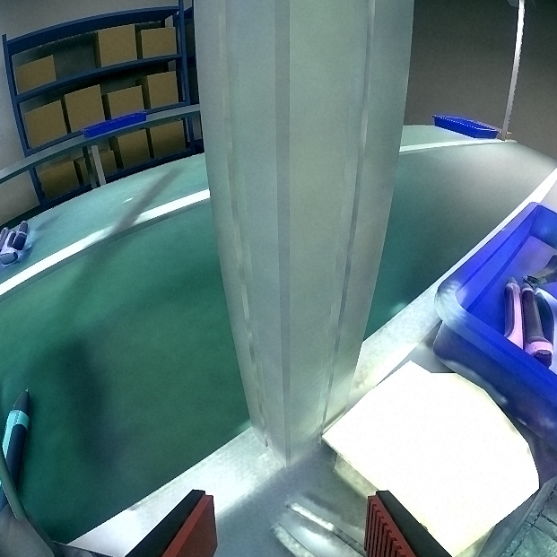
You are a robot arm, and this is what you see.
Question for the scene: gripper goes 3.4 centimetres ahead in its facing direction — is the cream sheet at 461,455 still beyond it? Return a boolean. True
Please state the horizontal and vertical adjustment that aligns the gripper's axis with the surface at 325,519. Right 2.0 centimetres, down 4.2 centimetres
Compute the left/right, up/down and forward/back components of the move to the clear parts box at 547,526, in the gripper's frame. Right 16.6 centimetres, down 6.1 centimetres, forward 4.5 centimetres
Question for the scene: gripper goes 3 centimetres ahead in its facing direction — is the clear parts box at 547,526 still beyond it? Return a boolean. True
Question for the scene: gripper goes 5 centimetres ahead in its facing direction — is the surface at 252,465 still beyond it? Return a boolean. True
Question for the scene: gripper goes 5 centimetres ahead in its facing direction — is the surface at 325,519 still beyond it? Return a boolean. True
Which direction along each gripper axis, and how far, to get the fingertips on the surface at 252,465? Left 2.6 centimetres, down 1.6 centimetres, forward 10.5 centimetres
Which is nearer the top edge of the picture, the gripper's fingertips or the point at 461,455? The point at 461,455
